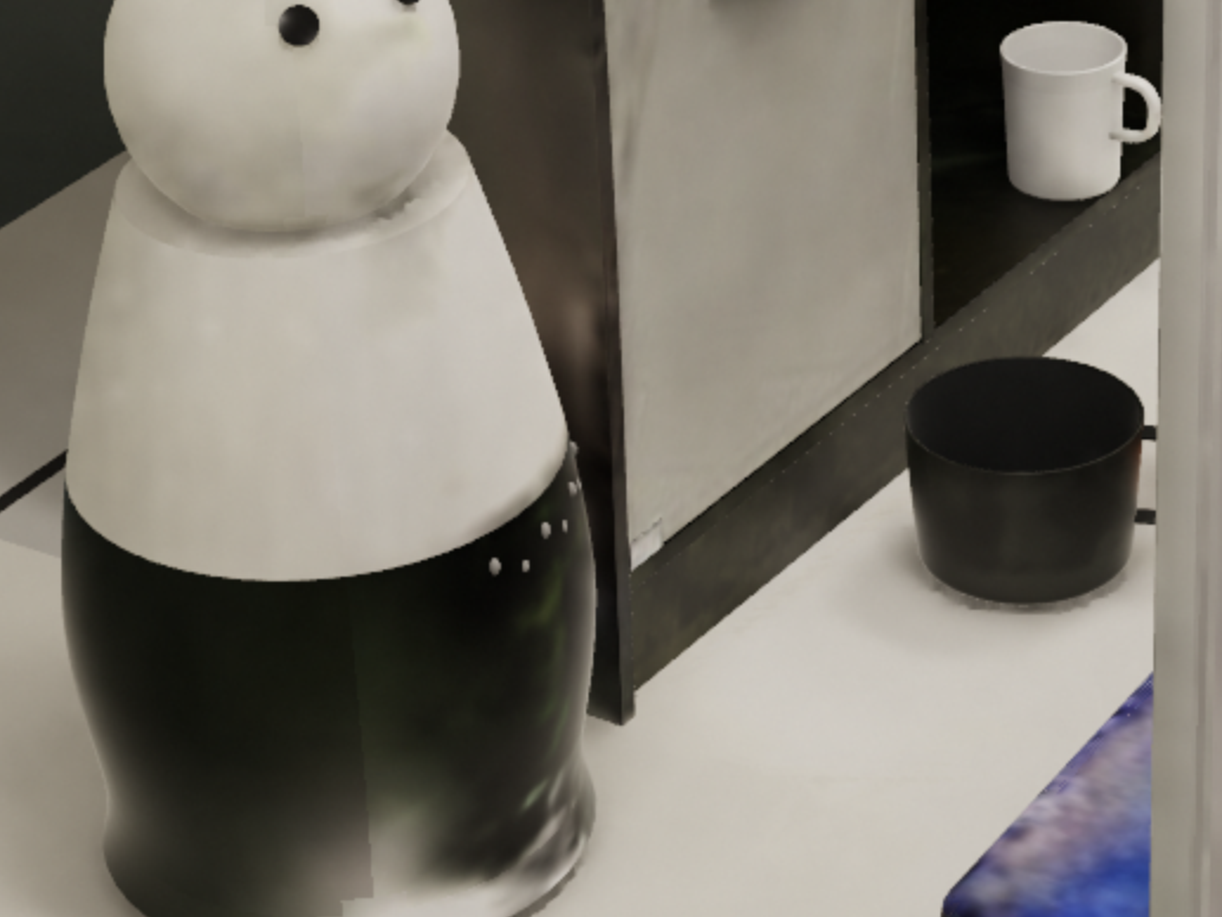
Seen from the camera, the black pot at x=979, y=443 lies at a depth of 8.2 ft.
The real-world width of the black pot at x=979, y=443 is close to 0.4 ft.
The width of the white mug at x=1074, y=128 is 0.3 ft.
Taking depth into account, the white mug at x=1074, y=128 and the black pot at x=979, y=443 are 0.8 ft apart.
